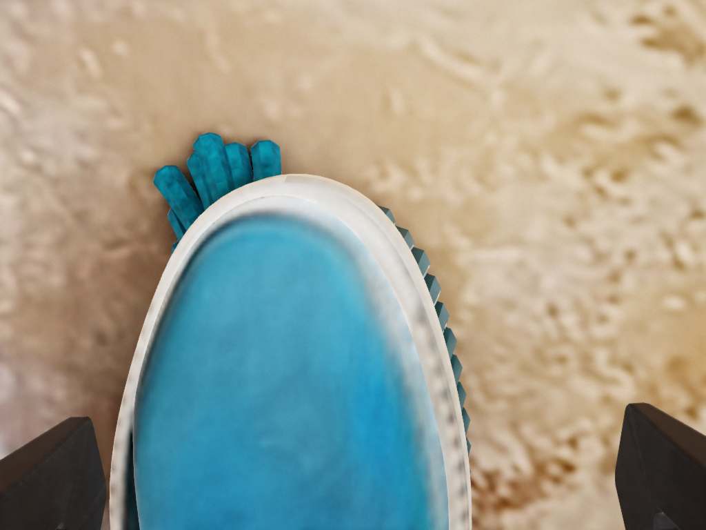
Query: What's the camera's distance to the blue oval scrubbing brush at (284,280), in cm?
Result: 13.2 cm
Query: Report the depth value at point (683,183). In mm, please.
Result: 156 mm
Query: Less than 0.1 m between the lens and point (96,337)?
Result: no
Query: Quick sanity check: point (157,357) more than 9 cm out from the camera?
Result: yes
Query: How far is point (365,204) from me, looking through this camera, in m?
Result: 0.135 m
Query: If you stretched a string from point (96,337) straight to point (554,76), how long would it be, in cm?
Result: 11.3 cm
